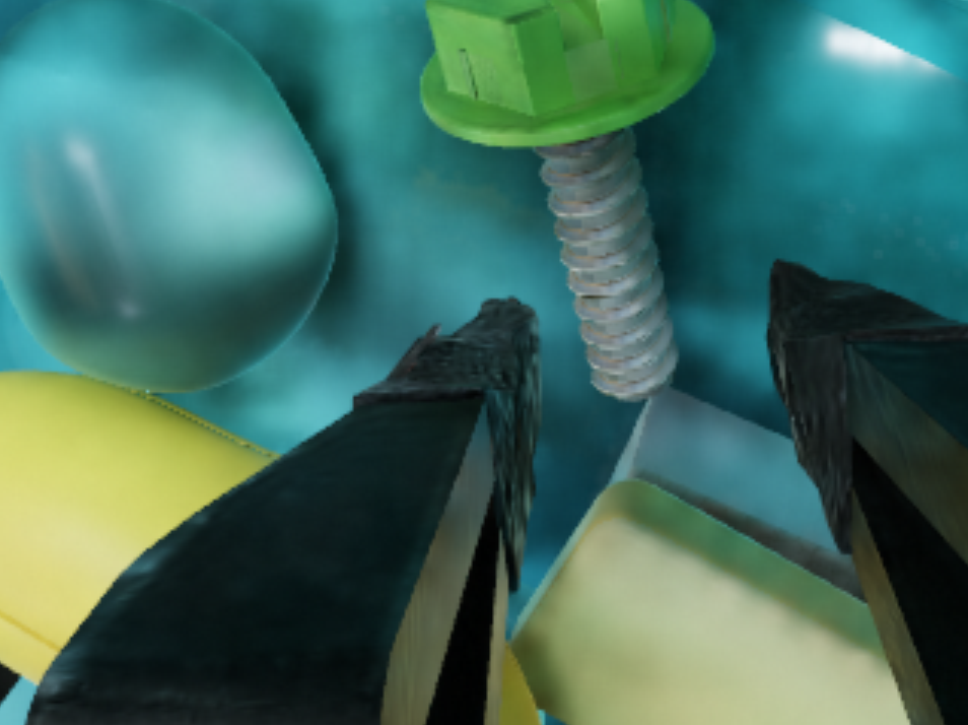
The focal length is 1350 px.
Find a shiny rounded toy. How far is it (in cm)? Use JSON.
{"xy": [156, 190], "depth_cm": 14.7}
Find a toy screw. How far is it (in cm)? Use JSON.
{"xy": [567, 74], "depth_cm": 13.8}
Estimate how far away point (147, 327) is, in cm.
14.8
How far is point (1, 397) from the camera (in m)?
0.15
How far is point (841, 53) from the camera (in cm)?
16.0
